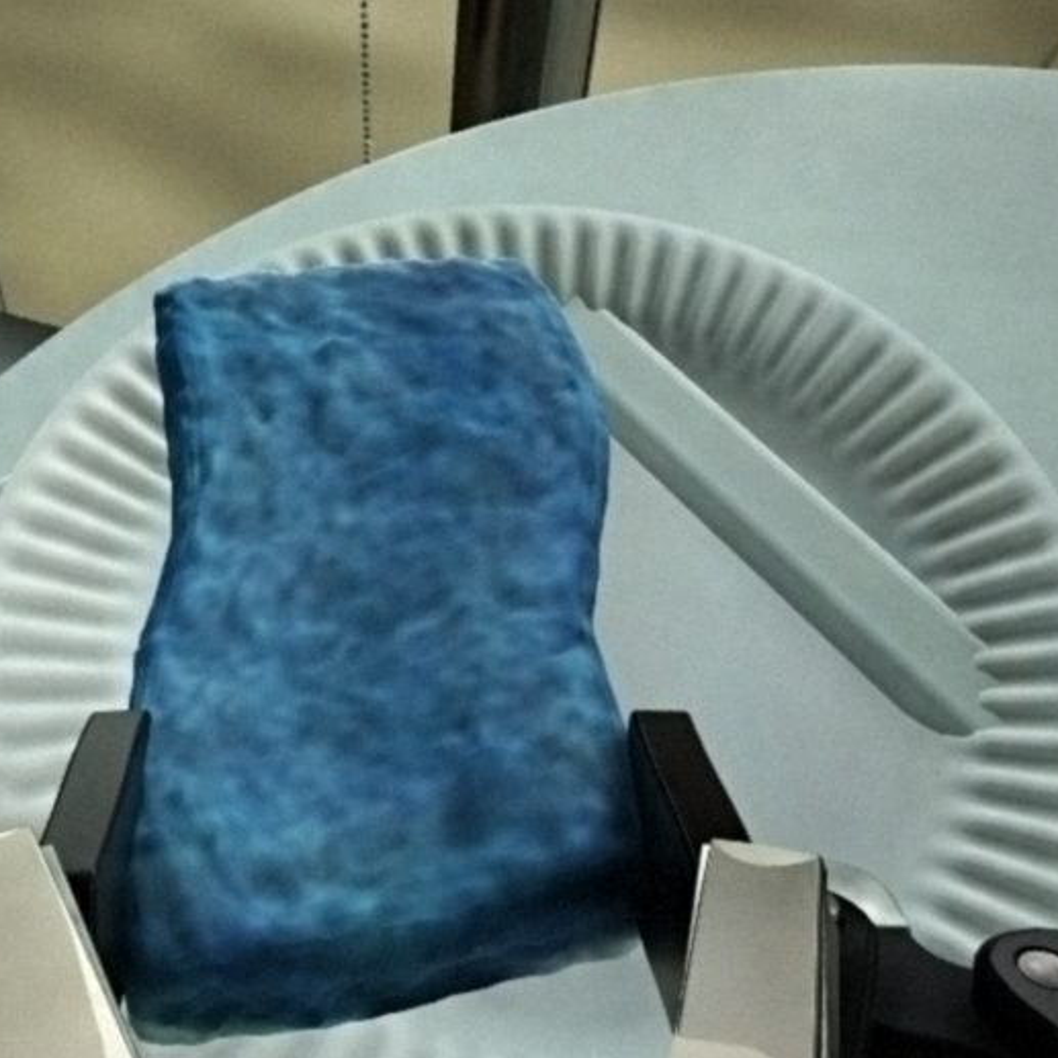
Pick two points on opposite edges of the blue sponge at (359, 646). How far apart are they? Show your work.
Physical size ≈ 5.8 cm
Endpoints: (133, 665), (592, 627)
Size in the image = √((592 - 133)² + (665 - 627)²) = 461 px
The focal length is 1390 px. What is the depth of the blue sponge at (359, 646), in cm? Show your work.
Distance from the camera = focal length · physical size / size in the image = 1390 · 5.8 / 461 = 17.5 cm
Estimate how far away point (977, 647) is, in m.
0.269
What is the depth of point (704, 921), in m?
0.110
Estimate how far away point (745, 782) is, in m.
0.254
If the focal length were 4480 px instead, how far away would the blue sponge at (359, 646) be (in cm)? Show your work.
Distance from the camera = focal length · physical size / size in the image = 4480 · 5.8 / 461 = 56.4 cm
